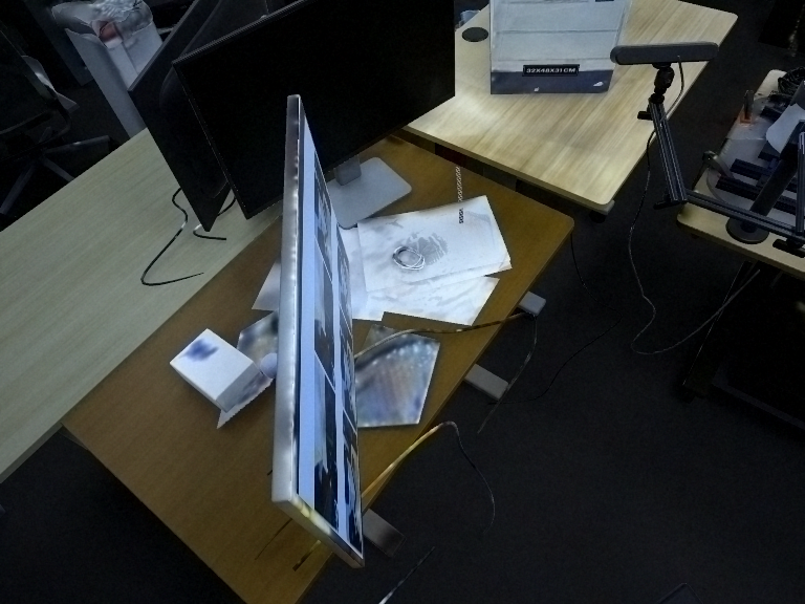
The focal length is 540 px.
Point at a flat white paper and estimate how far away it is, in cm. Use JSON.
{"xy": [480, 241], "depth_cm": 123.7}
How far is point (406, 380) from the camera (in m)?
1.046
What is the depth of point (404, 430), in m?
1.000
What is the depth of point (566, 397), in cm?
179.5
